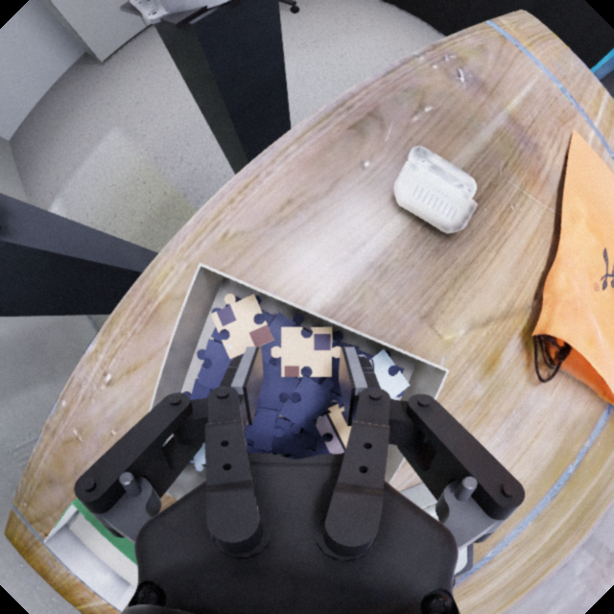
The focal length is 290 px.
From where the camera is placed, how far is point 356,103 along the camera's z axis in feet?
0.649

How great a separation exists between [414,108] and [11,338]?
118.9 cm

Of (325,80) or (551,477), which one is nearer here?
(551,477)

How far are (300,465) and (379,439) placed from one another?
24mm

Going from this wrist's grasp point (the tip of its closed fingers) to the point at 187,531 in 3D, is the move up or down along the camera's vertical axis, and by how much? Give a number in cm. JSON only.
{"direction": "down", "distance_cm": 2.5}

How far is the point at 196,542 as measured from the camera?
4.8 centimetres

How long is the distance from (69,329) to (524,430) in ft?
4.579

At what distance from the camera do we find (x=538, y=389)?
19.5 centimetres

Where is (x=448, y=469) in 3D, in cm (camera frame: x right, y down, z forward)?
(4.6, 5.3, 7.4)

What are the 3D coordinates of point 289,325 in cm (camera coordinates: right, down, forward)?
(-1.1, 1.2, 18.1)

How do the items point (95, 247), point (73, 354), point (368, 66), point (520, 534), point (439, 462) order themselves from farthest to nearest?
point (368, 66)
point (73, 354)
point (95, 247)
point (520, 534)
point (439, 462)

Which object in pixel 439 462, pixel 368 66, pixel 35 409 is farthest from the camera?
pixel 368 66

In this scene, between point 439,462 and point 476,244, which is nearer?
point 439,462

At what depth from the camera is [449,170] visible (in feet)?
0.618

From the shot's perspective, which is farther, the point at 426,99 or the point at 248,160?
the point at 248,160

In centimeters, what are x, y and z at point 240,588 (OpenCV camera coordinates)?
(-1.4, 6.1, 3.9)

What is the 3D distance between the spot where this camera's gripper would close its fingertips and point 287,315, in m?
0.053

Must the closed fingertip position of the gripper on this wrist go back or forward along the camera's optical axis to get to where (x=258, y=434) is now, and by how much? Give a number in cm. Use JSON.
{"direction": "forward", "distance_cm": 3.6}

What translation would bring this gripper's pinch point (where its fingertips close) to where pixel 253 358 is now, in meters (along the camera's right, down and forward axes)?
(-0.022, -0.007, -0.013)

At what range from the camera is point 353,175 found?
0.647 ft

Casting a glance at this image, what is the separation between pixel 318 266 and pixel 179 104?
4.836 feet

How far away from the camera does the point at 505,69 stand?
0.198 meters

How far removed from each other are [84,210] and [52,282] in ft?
3.603

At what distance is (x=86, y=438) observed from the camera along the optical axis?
0.197m

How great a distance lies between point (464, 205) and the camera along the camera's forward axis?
6.64 inches

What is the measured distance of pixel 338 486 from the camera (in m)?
0.060

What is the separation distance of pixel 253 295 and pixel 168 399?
94mm
